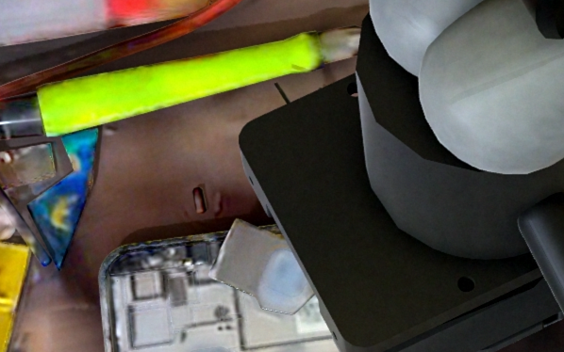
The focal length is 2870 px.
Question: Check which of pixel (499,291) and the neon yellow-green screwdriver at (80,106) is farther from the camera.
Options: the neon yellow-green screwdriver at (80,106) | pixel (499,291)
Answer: the neon yellow-green screwdriver at (80,106)

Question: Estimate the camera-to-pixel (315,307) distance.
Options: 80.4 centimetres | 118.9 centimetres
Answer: 80.4 centimetres

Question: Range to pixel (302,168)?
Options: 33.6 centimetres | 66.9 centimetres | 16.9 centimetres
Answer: 66.9 centimetres

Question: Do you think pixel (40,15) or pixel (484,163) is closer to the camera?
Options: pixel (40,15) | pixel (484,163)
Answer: pixel (484,163)

